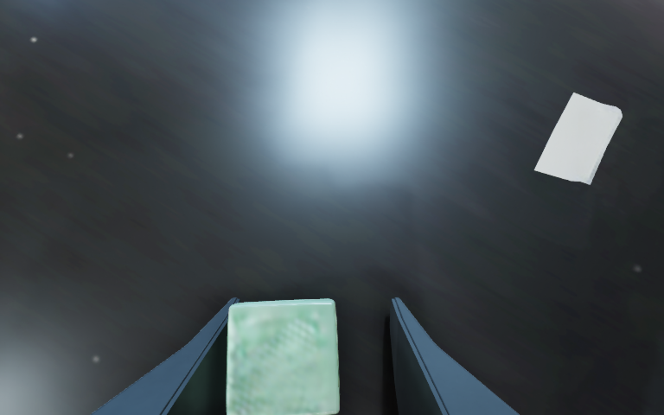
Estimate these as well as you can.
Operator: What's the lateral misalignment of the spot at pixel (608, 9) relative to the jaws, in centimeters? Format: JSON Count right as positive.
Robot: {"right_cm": 13.1}
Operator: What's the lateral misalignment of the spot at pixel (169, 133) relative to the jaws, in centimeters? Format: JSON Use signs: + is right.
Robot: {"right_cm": -5.7}
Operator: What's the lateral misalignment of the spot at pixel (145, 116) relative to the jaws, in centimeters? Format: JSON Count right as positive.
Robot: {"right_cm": -6.7}
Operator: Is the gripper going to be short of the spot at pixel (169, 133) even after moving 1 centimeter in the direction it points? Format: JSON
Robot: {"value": true}
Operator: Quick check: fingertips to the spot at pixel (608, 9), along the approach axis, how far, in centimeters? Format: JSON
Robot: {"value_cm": 6.8}
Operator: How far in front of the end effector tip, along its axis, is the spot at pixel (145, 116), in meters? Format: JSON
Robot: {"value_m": 0.033}
